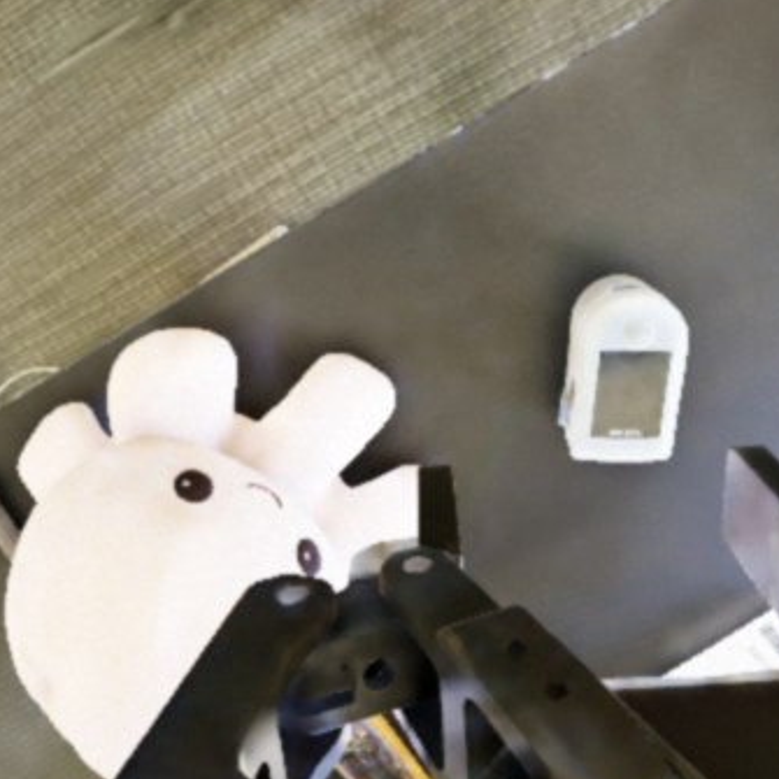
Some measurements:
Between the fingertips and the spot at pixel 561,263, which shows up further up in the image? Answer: The spot at pixel 561,263 is further up in the image.
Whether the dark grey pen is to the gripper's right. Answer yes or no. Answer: No
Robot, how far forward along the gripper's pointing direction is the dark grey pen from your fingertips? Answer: The dark grey pen is 13.7 cm ahead.
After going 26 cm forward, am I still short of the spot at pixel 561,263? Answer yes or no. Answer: No
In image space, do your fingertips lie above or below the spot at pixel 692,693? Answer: The fingertips appear above the spot at pixel 692,693 in the photo.
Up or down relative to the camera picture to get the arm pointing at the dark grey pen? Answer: Move the hand down.
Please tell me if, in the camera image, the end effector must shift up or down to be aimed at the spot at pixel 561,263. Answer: That's a move up.
